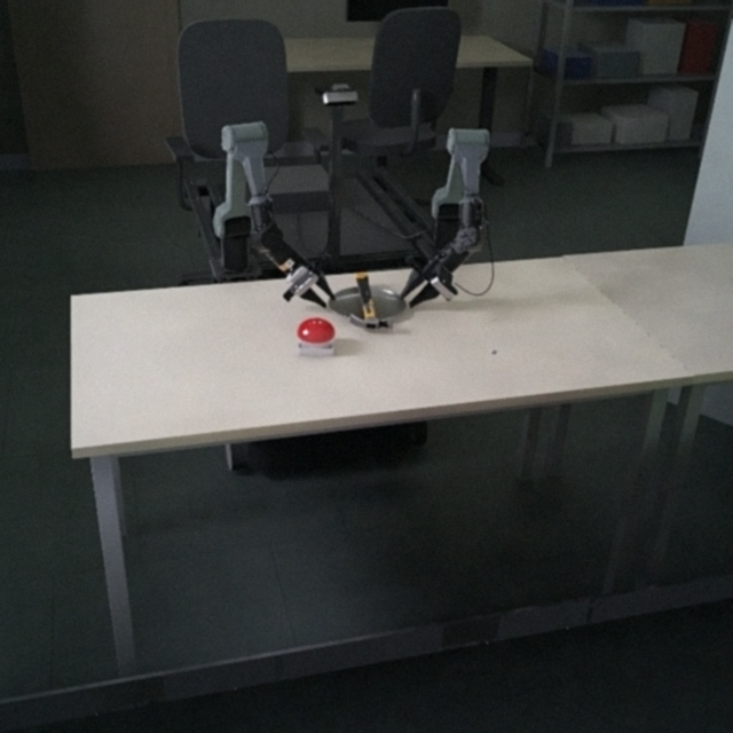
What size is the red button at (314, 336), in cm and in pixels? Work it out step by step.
True span ≈ 8.7 cm
Endpoints: (296, 336), (334, 337)
Apparent span = √((334 − 296)² + (337 − 336)²) = 38 px
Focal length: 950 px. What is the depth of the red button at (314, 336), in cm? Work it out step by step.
Distance = focal length × true span / apparent span = 950 × 8.7 / 38 = 217.5 cm
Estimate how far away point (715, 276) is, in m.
2.676
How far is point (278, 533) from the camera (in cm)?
279.8
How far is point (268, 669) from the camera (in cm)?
228.9
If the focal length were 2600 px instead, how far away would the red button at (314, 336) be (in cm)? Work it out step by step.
Distance = focal length × true span / apparent span = 2600 × 8.7 / 38 = 595.3 cm
